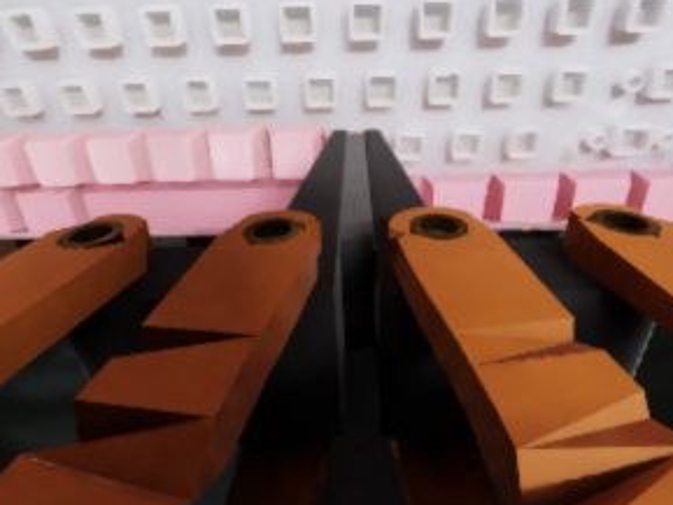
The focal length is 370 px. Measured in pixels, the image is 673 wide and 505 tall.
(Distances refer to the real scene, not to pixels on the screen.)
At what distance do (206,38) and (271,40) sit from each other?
19 millimetres

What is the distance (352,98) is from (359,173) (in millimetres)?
55

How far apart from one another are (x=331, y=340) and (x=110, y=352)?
0.076 ft

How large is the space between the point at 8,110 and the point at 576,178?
0.604 ft

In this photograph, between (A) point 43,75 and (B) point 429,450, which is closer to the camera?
(B) point 429,450

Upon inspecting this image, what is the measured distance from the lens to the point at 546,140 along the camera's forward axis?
0.119 m

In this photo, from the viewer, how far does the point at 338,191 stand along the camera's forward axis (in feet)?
0.198

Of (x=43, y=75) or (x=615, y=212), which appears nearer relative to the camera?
(x=615, y=212)

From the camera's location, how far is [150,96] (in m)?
0.111

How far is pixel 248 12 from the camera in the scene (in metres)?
0.098

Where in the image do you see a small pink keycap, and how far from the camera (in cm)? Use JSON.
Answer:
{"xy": [105, 147], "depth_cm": 11.5}

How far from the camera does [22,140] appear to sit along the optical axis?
0.120m

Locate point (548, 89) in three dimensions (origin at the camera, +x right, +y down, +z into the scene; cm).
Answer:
(6.7, -5.2, 10.7)

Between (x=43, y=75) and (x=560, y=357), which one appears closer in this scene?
(x=560, y=357)

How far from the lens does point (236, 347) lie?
0.081 feet

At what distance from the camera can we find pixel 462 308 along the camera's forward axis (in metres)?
0.026

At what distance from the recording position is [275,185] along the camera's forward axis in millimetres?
124

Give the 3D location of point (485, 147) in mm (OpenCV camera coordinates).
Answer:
(53, -37, 122)
